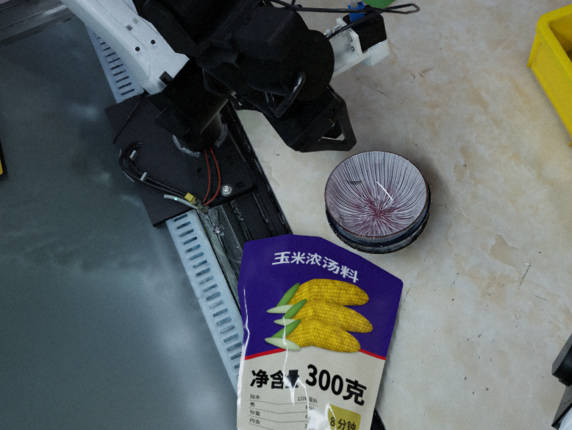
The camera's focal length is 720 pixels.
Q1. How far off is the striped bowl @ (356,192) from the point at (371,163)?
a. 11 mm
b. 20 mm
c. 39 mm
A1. c.

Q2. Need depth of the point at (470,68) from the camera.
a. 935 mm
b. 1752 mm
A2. a.

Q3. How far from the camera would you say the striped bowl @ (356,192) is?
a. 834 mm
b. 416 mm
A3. a.

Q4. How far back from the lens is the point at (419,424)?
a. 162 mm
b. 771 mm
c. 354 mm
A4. b.

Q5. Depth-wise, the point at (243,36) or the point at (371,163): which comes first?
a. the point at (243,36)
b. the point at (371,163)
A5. a.

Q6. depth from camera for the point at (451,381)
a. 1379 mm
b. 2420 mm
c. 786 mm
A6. c.

